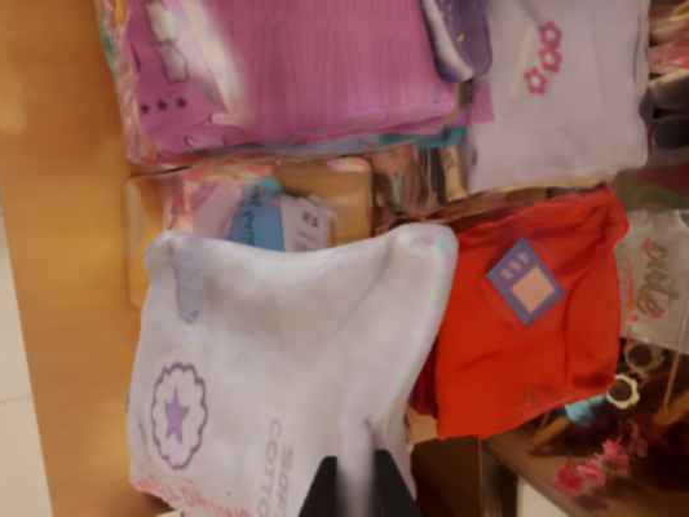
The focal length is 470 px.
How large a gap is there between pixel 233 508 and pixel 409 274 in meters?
0.119

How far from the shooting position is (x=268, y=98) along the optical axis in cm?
23.0

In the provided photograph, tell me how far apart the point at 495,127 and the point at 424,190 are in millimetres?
98

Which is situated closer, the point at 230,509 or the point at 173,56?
the point at 230,509

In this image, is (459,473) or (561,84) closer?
(561,84)

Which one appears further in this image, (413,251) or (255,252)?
(255,252)

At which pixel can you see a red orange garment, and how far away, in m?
(533,290), 0.438 m

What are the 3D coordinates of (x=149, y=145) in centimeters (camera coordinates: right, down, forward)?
(-13.4, -7.8, 32.8)

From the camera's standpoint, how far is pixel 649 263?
77.9cm

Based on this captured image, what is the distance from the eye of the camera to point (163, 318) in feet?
0.721

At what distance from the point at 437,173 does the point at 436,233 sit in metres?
0.270

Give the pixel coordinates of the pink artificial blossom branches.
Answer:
(613,455)

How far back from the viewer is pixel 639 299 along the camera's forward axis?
79.6 centimetres

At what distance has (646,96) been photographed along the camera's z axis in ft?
1.285

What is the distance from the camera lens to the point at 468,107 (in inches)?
14.11

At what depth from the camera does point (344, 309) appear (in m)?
0.145

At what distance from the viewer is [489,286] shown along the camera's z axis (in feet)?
1.372

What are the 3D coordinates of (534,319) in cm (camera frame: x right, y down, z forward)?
(18.2, 5.9, 45.3)

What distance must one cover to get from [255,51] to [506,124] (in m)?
0.199
